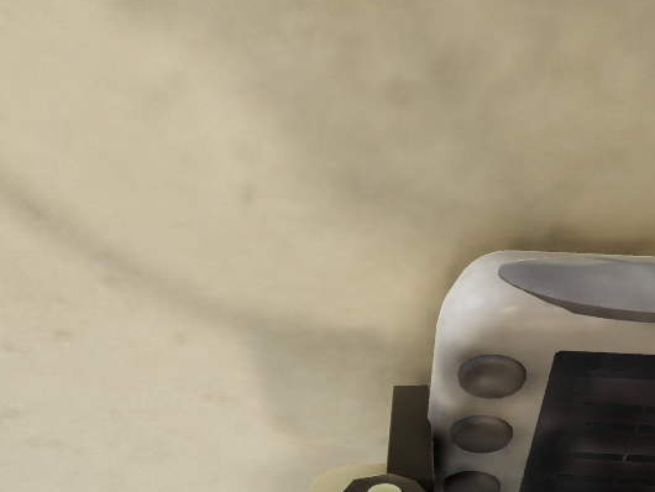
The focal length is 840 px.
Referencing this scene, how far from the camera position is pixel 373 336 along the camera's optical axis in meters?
0.157

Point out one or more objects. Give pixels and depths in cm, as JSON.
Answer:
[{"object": "kitchen timer", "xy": [536, 446], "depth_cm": 13.8}]

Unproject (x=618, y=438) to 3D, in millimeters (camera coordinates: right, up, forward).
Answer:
(47, -31, 134)

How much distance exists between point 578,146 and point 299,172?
0.140 ft

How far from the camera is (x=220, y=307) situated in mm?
154

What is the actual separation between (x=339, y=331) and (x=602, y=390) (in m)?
0.050

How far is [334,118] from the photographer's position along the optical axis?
0.124 m

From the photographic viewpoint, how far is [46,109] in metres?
0.127

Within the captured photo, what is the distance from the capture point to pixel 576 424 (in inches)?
5.21

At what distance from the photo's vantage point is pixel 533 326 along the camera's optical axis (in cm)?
11.7

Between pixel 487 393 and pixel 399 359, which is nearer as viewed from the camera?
pixel 487 393

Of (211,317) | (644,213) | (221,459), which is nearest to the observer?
(644,213)

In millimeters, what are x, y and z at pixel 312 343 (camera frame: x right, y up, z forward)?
(-3, -18, 159)

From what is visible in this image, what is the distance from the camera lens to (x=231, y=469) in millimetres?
191

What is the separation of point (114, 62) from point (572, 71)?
64 mm

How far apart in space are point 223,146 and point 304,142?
0.012 m

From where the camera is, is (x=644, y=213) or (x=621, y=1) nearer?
(x=621, y=1)

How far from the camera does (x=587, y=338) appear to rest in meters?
0.118
